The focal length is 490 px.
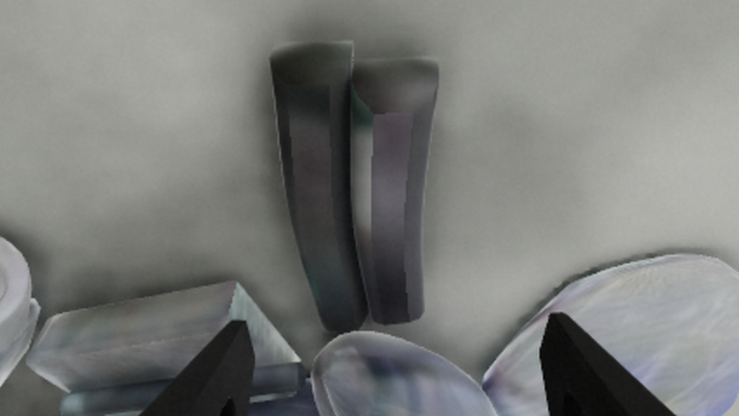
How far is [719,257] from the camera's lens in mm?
165

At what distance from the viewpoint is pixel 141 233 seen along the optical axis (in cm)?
16.0

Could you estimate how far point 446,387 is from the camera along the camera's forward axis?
176 mm

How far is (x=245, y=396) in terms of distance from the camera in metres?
0.105

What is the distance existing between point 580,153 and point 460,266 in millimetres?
58

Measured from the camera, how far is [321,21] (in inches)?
4.29

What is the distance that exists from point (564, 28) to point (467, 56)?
0.023 meters

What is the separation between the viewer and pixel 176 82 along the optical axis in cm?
12.1

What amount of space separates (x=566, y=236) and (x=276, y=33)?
110mm

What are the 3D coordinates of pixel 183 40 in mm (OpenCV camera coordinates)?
(-43, -39, 113)

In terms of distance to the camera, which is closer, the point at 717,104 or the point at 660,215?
the point at 717,104

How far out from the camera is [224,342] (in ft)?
0.311

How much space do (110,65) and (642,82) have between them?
13.0 centimetres

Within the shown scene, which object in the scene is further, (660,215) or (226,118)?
(660,215)

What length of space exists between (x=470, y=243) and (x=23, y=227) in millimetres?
144

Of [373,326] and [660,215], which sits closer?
[660,215]

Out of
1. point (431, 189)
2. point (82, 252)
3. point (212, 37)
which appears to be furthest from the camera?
point (82, 252)

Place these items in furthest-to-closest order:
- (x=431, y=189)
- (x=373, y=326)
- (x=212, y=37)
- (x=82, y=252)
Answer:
(x=373, y=326)
(x=82, y=252)
(x=431, y=189)
(x=212, y=37)

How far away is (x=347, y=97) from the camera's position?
0.357ft

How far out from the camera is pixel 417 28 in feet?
0.359

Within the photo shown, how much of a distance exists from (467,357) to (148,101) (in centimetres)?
16.4

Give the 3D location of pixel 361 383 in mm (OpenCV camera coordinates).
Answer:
(-2, 57, 160)

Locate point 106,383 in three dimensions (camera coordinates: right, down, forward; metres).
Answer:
(-0.099, 0.066, 0.190)
